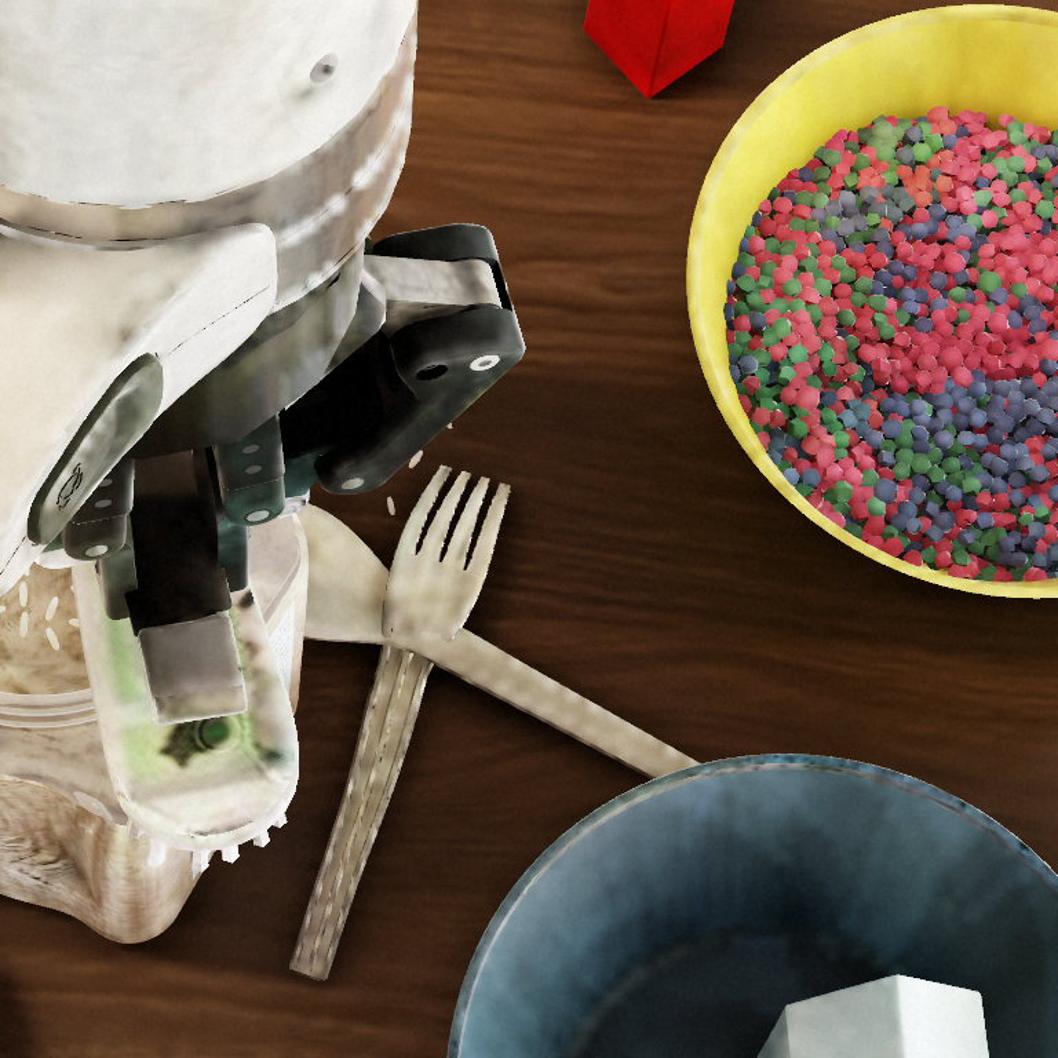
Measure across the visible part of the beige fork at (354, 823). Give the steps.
True size ≈ 9.3 cm
Opposite edges: (307, 976), (408, 651)
Size in pixels = √((408 − 307)² + (976 − 651)²) = 340 px
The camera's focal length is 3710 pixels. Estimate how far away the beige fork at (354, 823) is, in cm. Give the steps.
Distance from the camera = focal length × true size ÷ size in pixels = 3710 × 9.3 ÷ 340 = 101.5 cm
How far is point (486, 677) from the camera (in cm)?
99.5
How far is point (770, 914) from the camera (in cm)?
97.6
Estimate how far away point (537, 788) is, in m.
0.994
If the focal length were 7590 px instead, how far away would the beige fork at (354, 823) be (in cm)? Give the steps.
Distance from the camera = focal length × true size ÷ size in pixels = 7590 × 9.3 ÷ 340 = 207.6 cm
